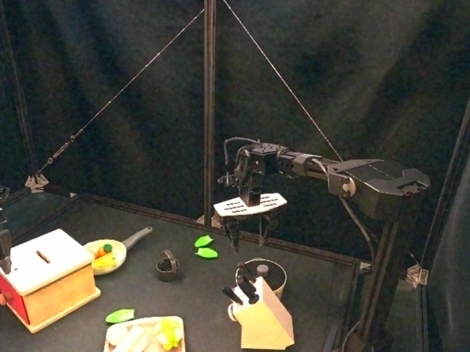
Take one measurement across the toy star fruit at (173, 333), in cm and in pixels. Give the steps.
Physical span ≈ 4.7 cm
Endpoints: (163, 345), (180, 327)
Span in pixels = sqrt((180 - 163)^2 + (345 - 327)^2) = 25 px
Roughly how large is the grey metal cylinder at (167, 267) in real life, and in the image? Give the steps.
Physical span ≈ 7.9 cm
Endpoints: (167, 250), (167, 282)
Span in pixels = 282 - 250 = 32 px
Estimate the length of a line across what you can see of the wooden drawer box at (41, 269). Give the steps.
Physical span ≈ 18.4 cm
Endpoints: (25, 242), (67, 314)
Span in pixels = sqrt((67 - 25)^2 + (314 - 242)^2) = 83 px
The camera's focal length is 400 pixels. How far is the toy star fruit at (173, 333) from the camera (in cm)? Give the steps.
Distance = focal length * physical span / span in pixels = 400 * 4.7 / 25 = 75.2 cm
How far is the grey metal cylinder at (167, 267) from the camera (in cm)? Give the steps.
Distance = focal length * physical span / span in pixels = 400 * 7.9 / 32 = 98.8 cm
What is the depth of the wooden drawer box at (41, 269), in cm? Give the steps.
Distance = focal length * physical span / span in pixels = 400 * 18.4 / 83 = 88.7 cm
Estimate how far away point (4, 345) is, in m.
0.782
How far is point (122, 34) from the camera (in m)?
1.009
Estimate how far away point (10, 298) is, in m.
0.814
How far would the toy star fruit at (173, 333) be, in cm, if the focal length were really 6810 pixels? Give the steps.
Distance = focal length * physical span / span in pixels = 6810 * 4.7 / 25 = 1280.3 cm
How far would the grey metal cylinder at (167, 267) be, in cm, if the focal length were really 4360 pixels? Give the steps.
Distance = focal length * physical span / span in pixels = 4360 * 7.9 / 32 = 1076.4 cm
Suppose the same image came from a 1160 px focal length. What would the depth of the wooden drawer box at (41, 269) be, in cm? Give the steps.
Distance = focal length * physical span / span in pixels = 1160 * 18.4 / 83 = 257.2 cm
